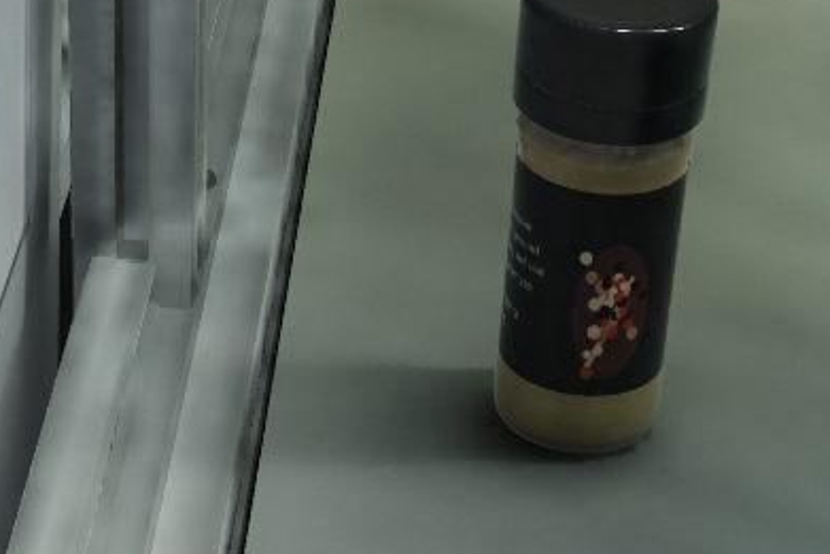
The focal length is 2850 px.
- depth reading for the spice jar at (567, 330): 61.5 cm.
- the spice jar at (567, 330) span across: 3.7 cm.
